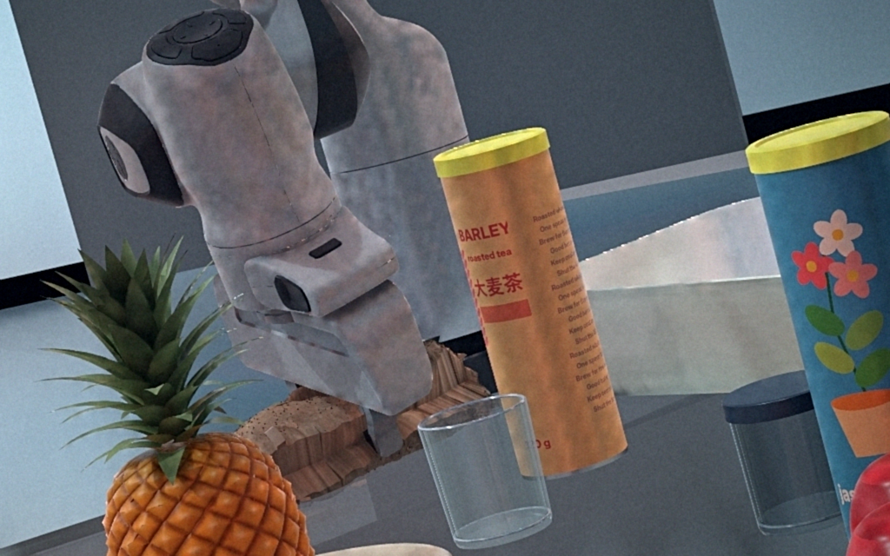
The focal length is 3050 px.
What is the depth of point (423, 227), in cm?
230.0
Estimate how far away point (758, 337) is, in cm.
184.2
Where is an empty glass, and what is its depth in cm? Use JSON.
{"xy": [469, 436], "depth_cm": 164.6}
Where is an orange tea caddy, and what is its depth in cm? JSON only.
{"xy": [526, 217], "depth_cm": 176.3}
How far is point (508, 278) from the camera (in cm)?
176.7
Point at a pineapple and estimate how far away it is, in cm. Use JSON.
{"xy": [241, 516], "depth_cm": 148.6}
